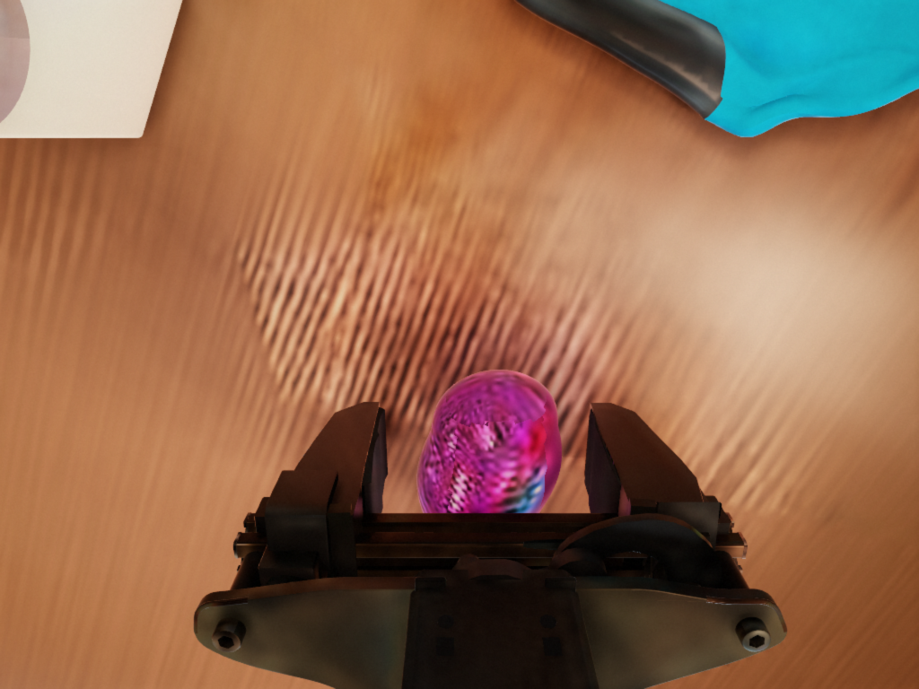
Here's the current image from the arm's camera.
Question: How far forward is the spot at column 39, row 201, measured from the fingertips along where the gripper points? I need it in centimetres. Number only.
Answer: 0.7

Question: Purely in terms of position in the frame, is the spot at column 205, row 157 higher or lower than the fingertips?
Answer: higher

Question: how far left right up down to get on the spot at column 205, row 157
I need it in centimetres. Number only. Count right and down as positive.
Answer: (-6.5, -7.1)

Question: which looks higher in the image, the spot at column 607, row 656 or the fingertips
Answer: the fingertips

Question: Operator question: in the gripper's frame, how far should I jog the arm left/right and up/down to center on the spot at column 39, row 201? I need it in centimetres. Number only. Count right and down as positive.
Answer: (-10.7, -6.1)

